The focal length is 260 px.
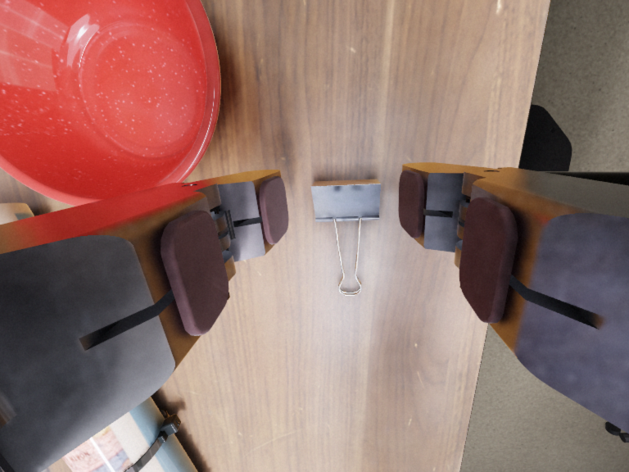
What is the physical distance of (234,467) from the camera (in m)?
0.301

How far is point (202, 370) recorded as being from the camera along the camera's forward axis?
10.78 inches

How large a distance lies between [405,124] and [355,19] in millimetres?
80

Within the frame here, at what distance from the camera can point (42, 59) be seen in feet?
0.671

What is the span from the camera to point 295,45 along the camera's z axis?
0.629ft

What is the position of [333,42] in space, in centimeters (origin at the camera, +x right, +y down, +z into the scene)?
(1.7, -13.9, 18.7)

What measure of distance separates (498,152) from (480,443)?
177.4cm

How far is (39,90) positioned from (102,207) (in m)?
0.215

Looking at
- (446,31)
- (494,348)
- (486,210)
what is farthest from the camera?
(494,348)

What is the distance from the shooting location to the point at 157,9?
19.0cm

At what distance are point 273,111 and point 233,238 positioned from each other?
0.437ft

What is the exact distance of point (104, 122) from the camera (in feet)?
0.736

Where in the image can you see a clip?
[341, 194]

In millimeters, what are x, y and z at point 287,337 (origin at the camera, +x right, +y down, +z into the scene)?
(-21, 97, 252)

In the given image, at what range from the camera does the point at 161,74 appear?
0.210 metres

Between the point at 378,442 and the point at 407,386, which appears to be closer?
the point at 407,386

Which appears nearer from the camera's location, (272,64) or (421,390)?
(272,64)

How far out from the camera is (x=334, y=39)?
18.7cm
